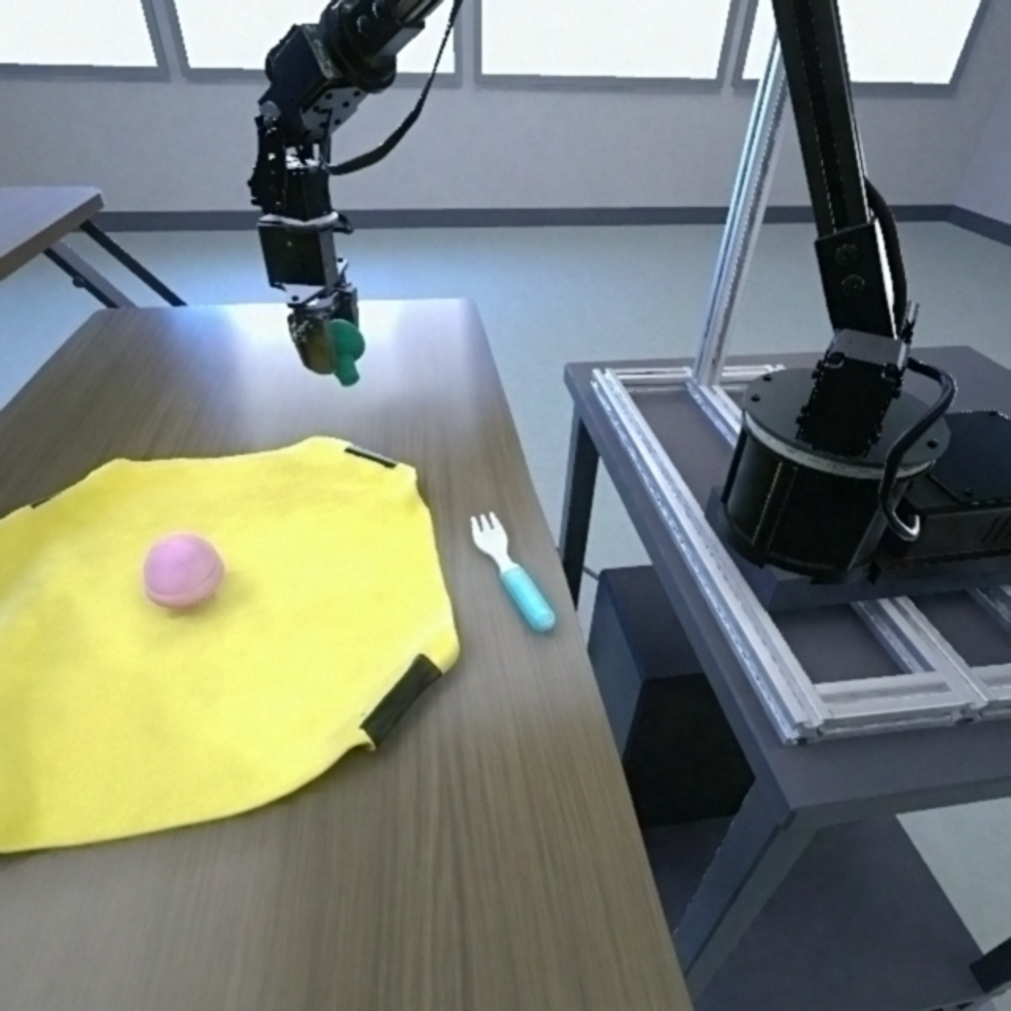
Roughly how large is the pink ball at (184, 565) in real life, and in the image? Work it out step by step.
Physical span ~ 4.3 cm
Edges: (184, 532), (184, 608)
Apparent span = 608 - 532 = 76 px
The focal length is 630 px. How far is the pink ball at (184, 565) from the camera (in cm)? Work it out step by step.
Distance from the camera = focal length * physical span / apparent span = 630 * 4.3 / 76 = 35.6 cm
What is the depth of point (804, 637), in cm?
37.2
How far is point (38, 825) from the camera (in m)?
0.273
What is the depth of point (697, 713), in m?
0.681
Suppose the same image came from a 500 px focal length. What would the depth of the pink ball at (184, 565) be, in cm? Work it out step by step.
Distance from the camera = focal length * physical span / apparent span = 500 * 4.3 / 76 = 28.3 cm
